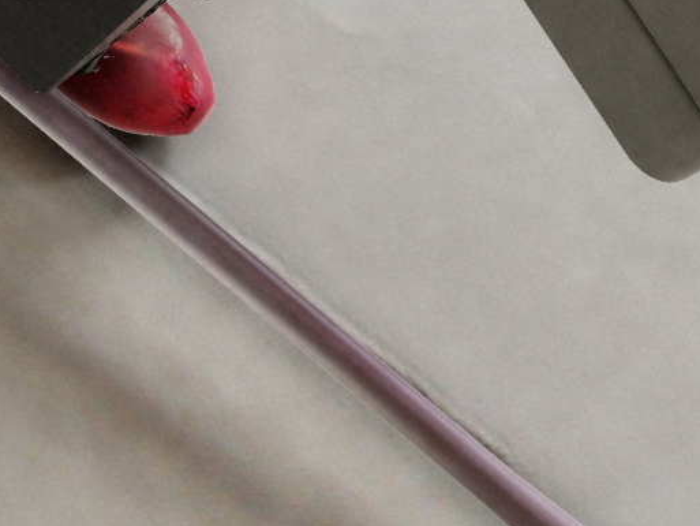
* **sensor-to-pixel column 435, row 202 distance:** 0.354 m.
* **lens-to-pixel column 37, row 278 distance:** 0.338 m.
* **measured depth of pixel column 414, row 101:** 0.363 m.
